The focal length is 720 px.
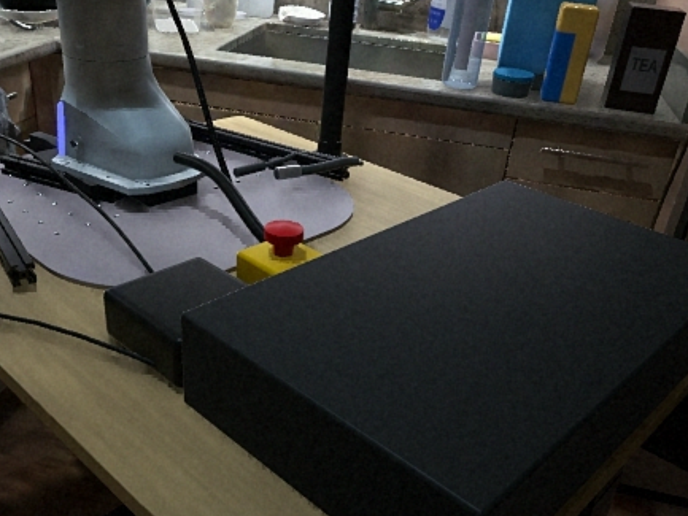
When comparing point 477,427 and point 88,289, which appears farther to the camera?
point 88,289

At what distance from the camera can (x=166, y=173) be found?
92.8cm

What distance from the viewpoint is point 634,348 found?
0.564 m

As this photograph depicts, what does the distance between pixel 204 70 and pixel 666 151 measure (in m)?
0.954

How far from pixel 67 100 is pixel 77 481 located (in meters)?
0.982

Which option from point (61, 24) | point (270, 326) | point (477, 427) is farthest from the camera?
point (61, 24)

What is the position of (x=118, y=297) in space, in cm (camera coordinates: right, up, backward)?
(-20.4, -3.6, -64.0)

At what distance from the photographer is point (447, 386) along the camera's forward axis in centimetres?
49.9

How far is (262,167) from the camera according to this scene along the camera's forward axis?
1.043 meters

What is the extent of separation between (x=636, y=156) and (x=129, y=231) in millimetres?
1052

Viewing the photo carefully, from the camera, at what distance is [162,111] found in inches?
36.81

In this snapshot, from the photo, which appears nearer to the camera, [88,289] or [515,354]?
[515,354]

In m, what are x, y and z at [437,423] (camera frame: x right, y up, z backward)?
(0.060, -0.107, -0.463)

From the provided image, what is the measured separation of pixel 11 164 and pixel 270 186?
1.163 feet

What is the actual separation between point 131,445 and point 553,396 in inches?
12.49

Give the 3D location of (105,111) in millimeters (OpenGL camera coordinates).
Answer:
(-301, 184, -905)

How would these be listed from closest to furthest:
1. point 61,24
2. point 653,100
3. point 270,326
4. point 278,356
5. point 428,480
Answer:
point 428,480, point 278,356, point 270,326, point 61,24, point 653,100

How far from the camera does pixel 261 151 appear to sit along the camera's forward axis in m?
1.122

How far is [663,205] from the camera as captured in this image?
57.90 inches

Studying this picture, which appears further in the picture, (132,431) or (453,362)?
(132,431)

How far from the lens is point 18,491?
152.4 cm

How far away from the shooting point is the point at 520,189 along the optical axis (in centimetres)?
85.3

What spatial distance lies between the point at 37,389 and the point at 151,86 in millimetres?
489
